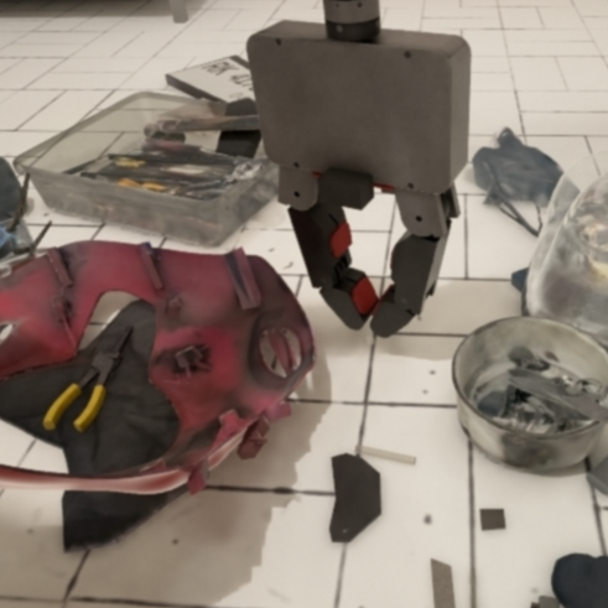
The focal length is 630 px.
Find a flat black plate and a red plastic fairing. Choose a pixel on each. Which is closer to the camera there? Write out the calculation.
Flat black plate: pixel (348, 489), depth ≈ 52.5 cm
Red plastic fairing: pixel (206, 305), depth ≈ 68.4 cm
Compare the depths: 52.5 < 68.4
Closer: flat black plate
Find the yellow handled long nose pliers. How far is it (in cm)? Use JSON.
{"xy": [100, 365], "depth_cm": 62.8}
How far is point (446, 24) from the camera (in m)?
1.58
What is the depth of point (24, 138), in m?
1.11
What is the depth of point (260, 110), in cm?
53.7
